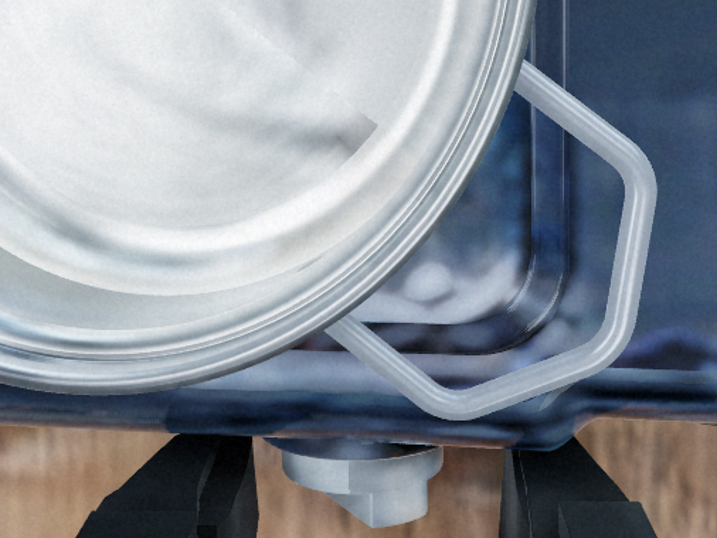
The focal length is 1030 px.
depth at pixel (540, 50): 14.1 centimeters
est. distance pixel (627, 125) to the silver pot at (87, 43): 7.5 centimeters
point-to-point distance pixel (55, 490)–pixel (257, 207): 10.3 centimeters
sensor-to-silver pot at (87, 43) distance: 14.2 centimeters
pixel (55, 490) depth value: 21.6 centimeters
